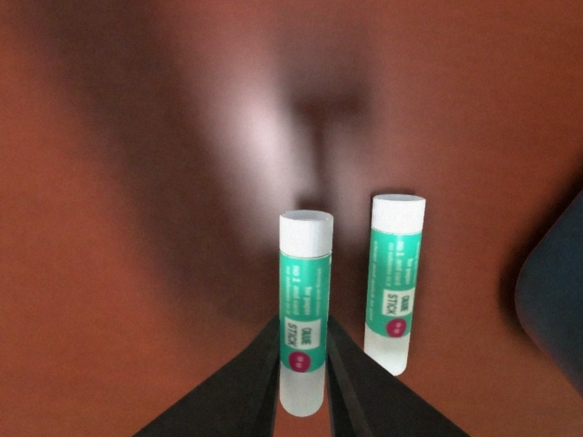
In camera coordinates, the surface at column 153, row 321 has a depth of 16 cm.
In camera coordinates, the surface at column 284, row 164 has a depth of 13 cm.
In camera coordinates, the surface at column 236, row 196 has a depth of 14 cm.
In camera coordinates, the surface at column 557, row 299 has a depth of 11 cm.
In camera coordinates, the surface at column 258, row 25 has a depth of 12 cm.
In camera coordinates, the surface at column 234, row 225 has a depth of 14 cm.
